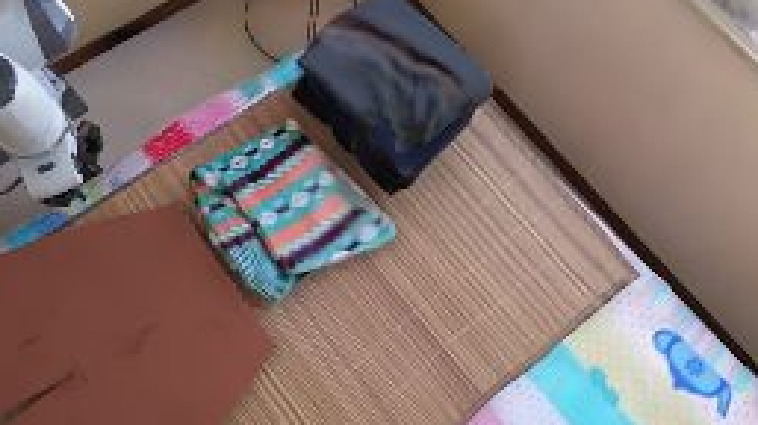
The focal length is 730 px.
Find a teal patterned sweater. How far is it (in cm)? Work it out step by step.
Position in the image: (293, 184)
Edge pixels: (215, 247), (347, 174)
Size in pixels = √((347 - 215)² + (247 - 174)²) = 151 px
True size ≈ 28.4 cm
Distance = focal length × true size / size in pixels = 730 × 28.4 / 151 = 137.3 cm
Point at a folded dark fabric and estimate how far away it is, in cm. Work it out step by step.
Position in the image: (387, 78)
Edge pixels: (336, 16), (450, 123)
Size in pixels = √((450 - 336)² + (123 - 16)²) = 156 px
True size ≈ 30.6 cm
Distance = focal length × true size / size in pixels = 730 × 30.6 / 156 = 143.2 cm
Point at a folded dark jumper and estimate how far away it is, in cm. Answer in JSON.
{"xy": [367, 149], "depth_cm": 134.5}
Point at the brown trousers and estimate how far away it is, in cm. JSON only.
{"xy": [72, 302], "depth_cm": 130.5}
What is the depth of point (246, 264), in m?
1.33
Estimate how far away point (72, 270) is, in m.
1.33
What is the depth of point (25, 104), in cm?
85.7
